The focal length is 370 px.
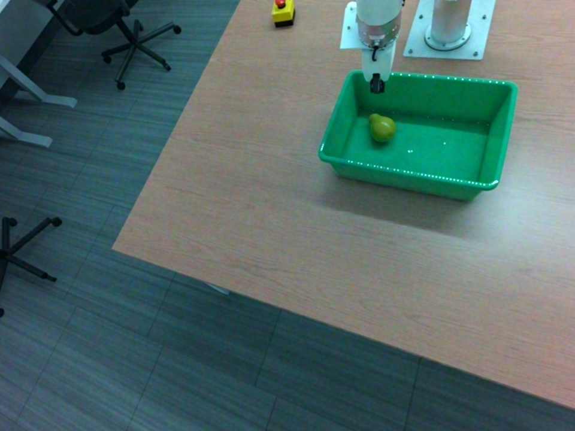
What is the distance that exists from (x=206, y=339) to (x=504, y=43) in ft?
5.208

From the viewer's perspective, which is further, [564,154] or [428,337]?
[564,154]

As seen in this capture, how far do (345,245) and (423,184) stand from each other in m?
0.242

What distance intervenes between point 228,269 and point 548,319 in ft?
2.420

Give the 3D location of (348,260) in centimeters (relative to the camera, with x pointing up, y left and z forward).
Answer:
(-11.3, -15.3, 94.6)

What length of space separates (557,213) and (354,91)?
1.901ft

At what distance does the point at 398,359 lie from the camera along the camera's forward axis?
1498 millimetres

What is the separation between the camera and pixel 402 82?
3.287 ft

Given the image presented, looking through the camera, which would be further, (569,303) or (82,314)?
(82,314)

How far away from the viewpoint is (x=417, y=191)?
0.978 meters

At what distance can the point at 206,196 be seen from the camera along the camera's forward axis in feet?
3.717

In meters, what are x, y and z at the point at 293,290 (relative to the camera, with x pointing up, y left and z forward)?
(-0.191, -0.013, 0.947)

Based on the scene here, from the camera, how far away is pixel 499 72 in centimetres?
106.8

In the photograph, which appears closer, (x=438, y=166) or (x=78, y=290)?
(x=438, y=166)

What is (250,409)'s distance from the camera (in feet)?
5.065

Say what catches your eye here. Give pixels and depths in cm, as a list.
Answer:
- stop button (281, 13): 131.0 cm
- yellow green pear (386, 132): 100.7 cm

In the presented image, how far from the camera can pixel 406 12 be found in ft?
4.083

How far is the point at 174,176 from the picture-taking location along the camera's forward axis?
1.195m
